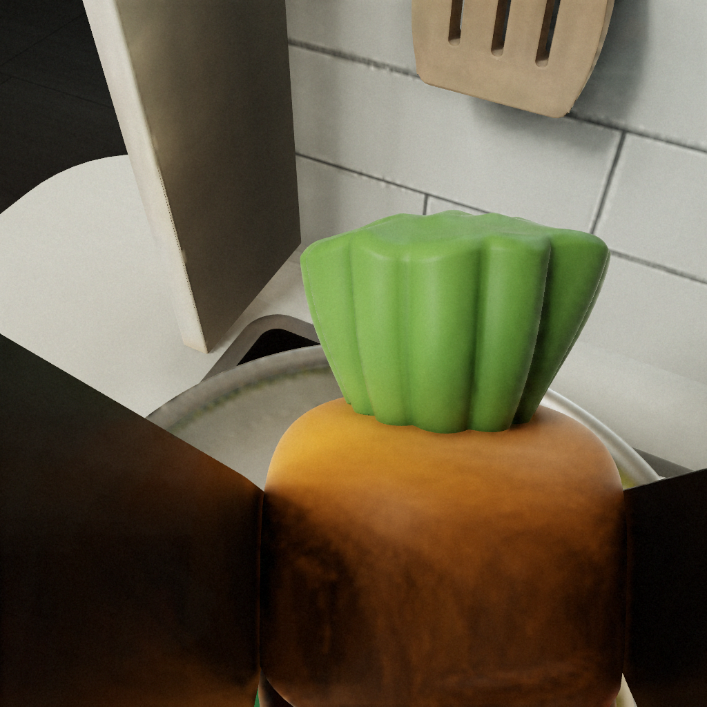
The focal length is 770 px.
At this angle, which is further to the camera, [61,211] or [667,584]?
[61,211]

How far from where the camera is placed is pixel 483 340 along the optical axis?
65mm

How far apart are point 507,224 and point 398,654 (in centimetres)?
3.8

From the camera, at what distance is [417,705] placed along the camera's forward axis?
0.204 ft

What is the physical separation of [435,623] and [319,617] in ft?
0.03

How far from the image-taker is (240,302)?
247mm

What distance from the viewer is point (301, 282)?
0.857 ft

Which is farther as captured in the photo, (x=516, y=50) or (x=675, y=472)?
(x=675, y=472)

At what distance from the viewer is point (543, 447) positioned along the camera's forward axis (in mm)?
67

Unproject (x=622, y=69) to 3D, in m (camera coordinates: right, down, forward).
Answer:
(0.063, -0.066, 0.180)

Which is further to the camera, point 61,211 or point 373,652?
point 61,211

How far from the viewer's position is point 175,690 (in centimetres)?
4.5

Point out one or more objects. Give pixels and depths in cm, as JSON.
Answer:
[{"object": "wooden slotted spatula", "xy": [469, 63], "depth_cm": 17.1}]

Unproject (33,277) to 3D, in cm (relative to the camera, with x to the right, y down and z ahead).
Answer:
(-10.9, -2.6, 26.3)

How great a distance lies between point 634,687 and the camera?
72 mm

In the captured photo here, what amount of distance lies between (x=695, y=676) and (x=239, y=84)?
0.595 feet

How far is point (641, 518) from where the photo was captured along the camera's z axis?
0.231 feet

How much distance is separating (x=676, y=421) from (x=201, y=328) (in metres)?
0.14
